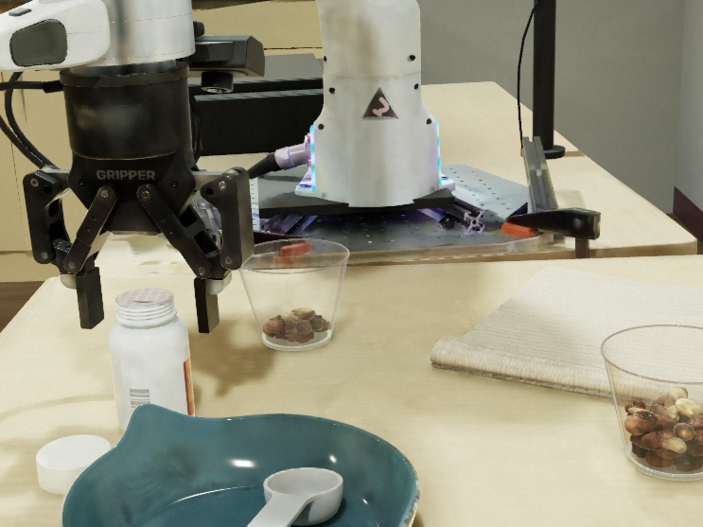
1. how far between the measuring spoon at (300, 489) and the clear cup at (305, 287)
22.6 cm
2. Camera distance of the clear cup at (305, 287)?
80.1 cm
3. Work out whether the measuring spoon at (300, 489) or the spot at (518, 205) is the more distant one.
the spot at (518, 205)
